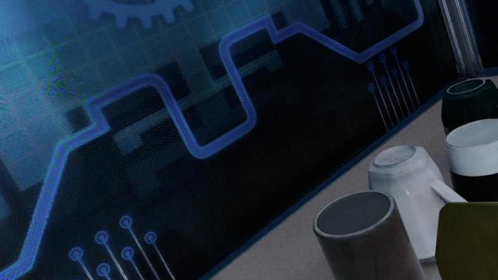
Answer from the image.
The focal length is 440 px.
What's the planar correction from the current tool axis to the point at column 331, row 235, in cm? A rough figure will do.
8 centimeters right; 12 centimeters down
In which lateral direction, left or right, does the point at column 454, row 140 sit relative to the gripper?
right
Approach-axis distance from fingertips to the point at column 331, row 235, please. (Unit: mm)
255 millimeters
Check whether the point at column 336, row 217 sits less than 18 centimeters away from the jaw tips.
no
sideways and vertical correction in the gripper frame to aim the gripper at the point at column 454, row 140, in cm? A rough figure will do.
23 centimeters right; 7 centimeters down
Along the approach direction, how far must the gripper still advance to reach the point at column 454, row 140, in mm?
366 millimeters
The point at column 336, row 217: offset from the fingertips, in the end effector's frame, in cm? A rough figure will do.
9 centimeters right; 12 centimeters down; 29 centimeters forward
